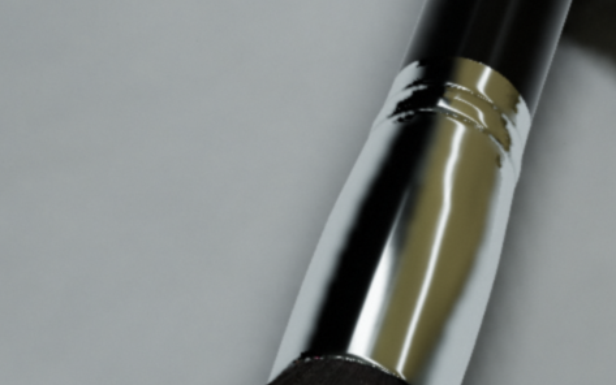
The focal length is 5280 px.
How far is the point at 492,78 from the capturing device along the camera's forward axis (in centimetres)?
60.2

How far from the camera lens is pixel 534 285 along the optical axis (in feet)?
1.978

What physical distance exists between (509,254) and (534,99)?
1.8 cm

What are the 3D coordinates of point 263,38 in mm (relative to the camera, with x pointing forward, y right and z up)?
(628, -5, 18)

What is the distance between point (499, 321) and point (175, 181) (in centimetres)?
4.3

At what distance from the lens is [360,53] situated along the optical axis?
62.7cm

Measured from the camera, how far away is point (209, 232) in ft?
1.993

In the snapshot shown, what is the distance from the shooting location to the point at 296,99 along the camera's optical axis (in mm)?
622

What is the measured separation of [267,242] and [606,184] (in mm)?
40

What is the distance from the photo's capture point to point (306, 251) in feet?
1.987

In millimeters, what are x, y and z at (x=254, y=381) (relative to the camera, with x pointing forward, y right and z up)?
(592, -6, -21)

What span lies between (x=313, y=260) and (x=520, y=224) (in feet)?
0.110

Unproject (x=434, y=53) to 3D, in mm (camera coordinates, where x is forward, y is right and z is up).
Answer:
(604, 14, 16)

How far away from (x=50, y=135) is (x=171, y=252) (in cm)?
2.3

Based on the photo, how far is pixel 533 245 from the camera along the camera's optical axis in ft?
1.992

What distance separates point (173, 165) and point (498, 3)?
4.2 centimetres

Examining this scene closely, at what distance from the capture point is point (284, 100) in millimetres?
622

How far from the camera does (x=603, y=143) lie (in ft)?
2.028
